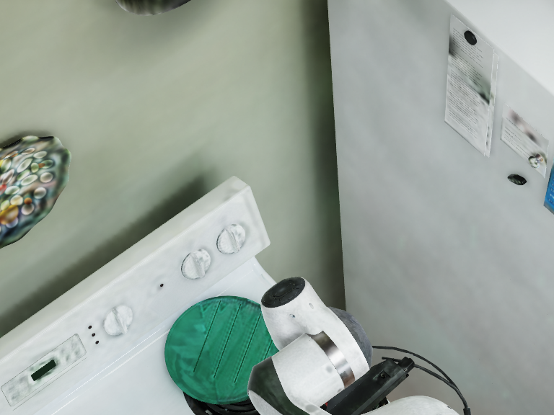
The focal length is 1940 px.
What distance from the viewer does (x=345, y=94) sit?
3.104 m

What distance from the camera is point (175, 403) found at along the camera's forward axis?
315.1 centimetres

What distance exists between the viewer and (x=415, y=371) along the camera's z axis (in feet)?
11.949

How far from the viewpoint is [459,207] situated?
118.20 inches

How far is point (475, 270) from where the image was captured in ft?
10.180

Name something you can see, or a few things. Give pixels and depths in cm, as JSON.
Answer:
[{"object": "stove knob", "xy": [114, 316], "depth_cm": 301.2}, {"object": "white paper note", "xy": [475, 93], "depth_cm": 269.8}, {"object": "small note", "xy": [513, 124], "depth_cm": 266.9}]

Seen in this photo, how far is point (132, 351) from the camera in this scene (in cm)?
319.5

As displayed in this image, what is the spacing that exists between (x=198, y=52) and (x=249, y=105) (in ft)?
0.767

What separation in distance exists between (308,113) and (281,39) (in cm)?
25.2

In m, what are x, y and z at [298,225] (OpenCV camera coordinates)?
(0.039, 0.034, 3.575)

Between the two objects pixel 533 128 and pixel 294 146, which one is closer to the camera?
pixel 533 128

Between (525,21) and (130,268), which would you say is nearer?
(525,21)

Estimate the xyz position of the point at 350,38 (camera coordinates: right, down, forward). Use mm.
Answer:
(113, -257, 2952)

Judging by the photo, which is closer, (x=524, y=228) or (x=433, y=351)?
(x=524, y=228)

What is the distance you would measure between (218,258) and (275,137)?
0.291 metres

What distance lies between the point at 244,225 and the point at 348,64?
1.017ft

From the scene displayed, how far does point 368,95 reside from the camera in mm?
3031

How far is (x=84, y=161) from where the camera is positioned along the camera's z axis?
294.5 centimetres
